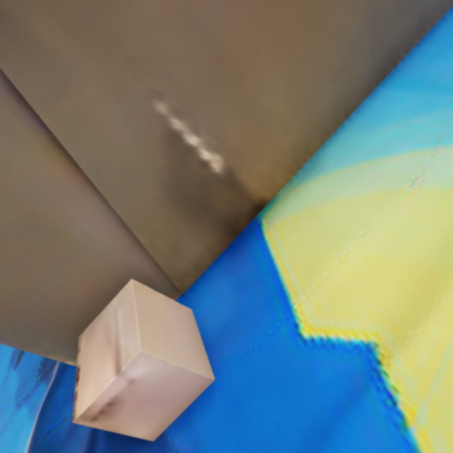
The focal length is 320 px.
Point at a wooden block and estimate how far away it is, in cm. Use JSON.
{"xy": [121, 388], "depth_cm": 14.7}
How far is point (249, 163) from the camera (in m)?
0.19
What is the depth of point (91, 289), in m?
0.20
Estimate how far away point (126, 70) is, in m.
0.14
